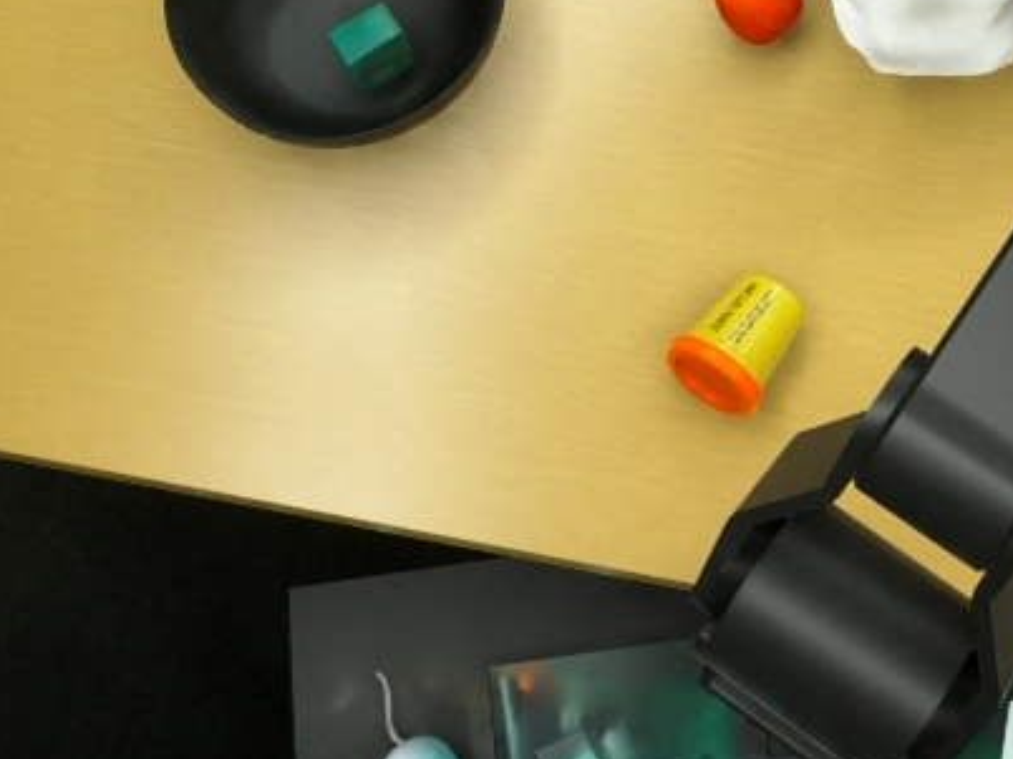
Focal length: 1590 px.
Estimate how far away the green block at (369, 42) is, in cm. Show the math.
True span ~ 3.8 cm
Opposite edges: (355, 17), (390, 79)
Apparent span = sqrt((390 - 355)**2 + (79 - 17)**2) = 71 px
Depth = focal length * true span / apparent span = 1590 * 3.8 / 71 = 85.1 cm
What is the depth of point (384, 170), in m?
0.832
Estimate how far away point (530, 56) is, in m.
0.854
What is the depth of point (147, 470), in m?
0.780
